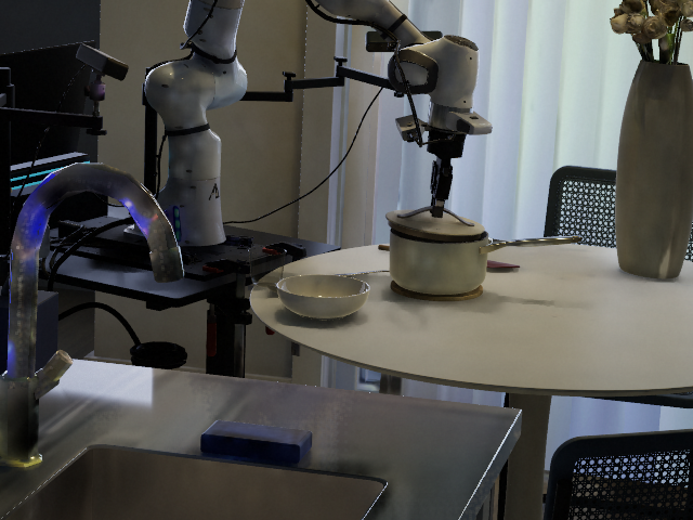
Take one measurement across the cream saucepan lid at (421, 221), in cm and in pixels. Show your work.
Physical span ≈ 20.0 cm
Opposite edges: (385, 215), (483, 231)
Span in pixels = √((483 − 385)² + (231 − 215)²) = 99 px
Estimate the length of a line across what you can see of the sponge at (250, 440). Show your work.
Physical span ≈ 13.8 cm
Opposite edges: (201, 435), (310, 448)
Span in pixels = √((310 − 201)² + (448 − 435)²) = 110 px
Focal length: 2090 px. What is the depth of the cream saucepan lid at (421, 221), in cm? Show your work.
Distance = focal length × physical span / span in pixels = 2090 × 20.0 / 99 = 422.2 cm
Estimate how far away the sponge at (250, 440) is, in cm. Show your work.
Distance = focal length × physical span / span in pixels = 2090 × 13.8 / 110 = 262.2 cm
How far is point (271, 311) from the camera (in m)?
4.03
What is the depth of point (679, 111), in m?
4.30
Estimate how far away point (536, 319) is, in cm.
404.9
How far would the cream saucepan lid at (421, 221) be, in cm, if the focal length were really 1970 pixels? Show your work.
Distance = focal length × physical span / span in pixels = 1970 × 20.0 / 99 = 398.0 cm
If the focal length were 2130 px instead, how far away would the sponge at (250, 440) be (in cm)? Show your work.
Distance = focal length × physical span / span in pixels = 2130 × 13.8 / 110 = 267.2 cm
